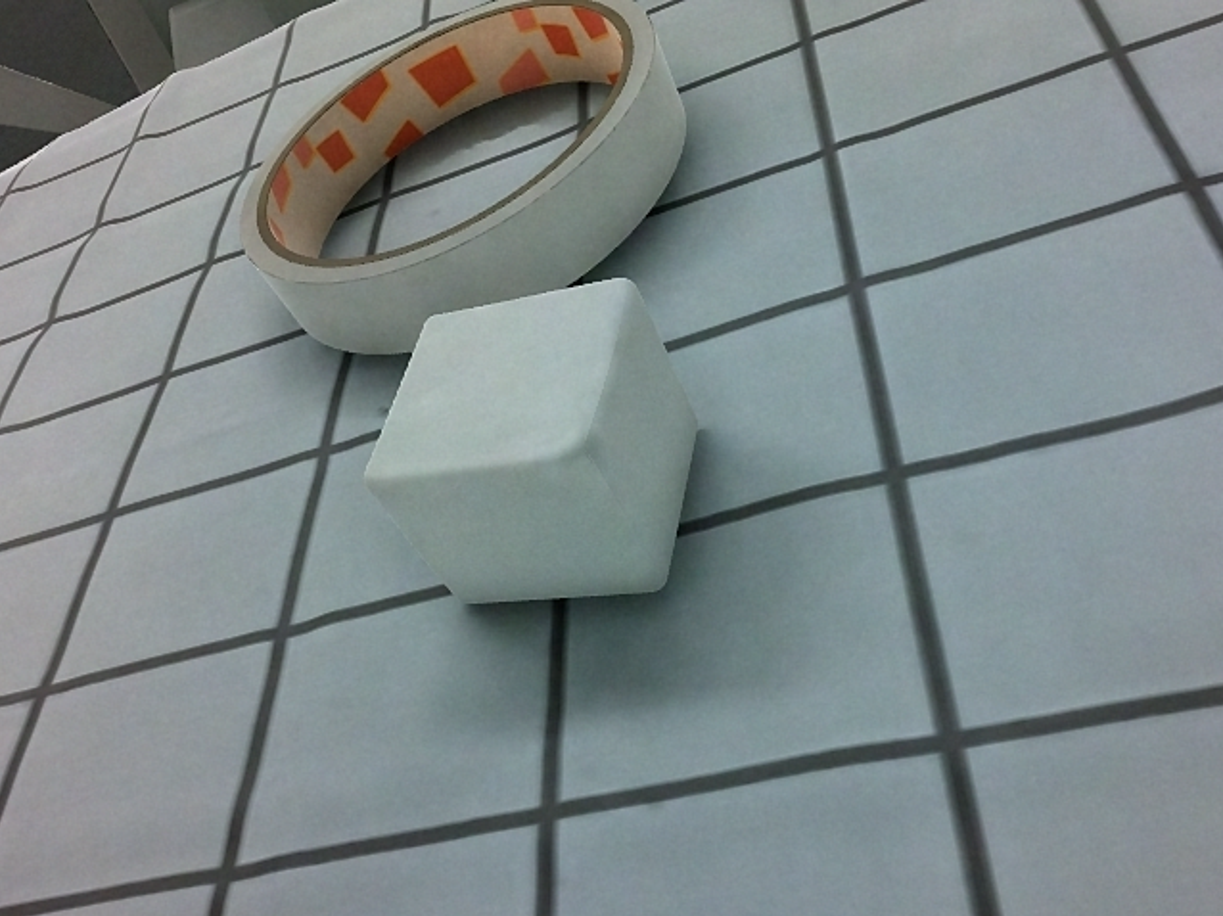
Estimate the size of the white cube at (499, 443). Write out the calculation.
True size ~ 4.5 cm
Edge pixels: (374, 451), (695, 431)
Size in the image = sqrt((695 - 374)**2 + (451 - 431)**2) = 322 px
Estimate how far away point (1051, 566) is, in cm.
13.1
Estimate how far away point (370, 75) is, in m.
0.246
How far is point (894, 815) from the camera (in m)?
0.120
